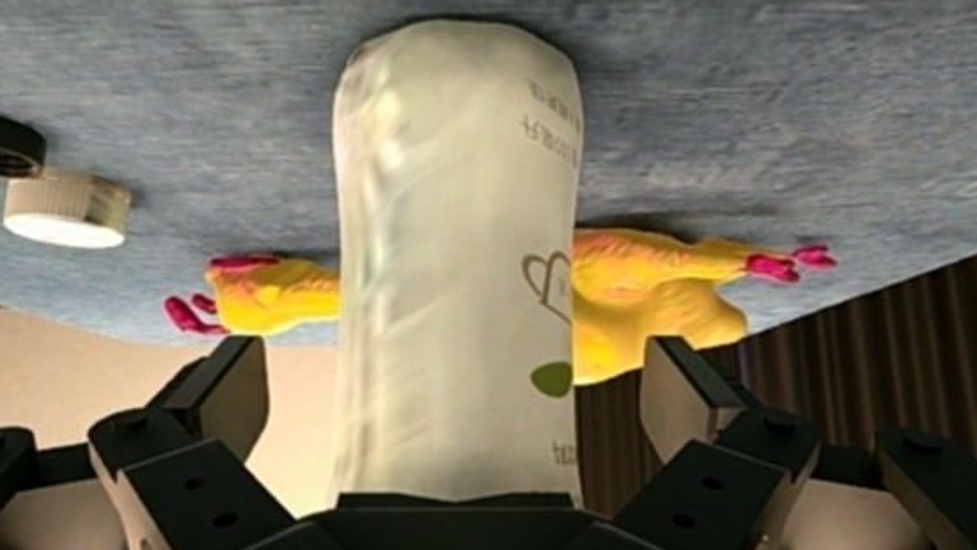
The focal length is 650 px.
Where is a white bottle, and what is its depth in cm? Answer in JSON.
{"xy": [470, 329], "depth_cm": 13.1}
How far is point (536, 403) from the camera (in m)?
0.133
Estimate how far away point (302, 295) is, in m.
0.323
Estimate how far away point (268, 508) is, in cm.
7.2
